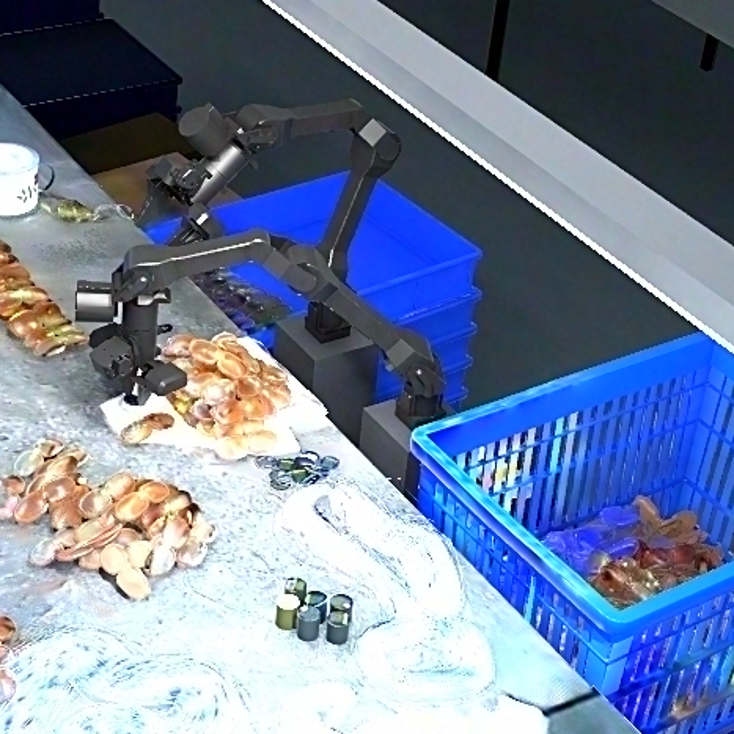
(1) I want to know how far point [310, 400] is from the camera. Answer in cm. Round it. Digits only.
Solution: 296
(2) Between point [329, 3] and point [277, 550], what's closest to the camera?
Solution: point [329, 3]
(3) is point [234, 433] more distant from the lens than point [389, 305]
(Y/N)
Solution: N.
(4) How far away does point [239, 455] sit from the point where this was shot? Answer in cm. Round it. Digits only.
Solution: 280
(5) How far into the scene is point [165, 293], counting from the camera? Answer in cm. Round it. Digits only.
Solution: 274
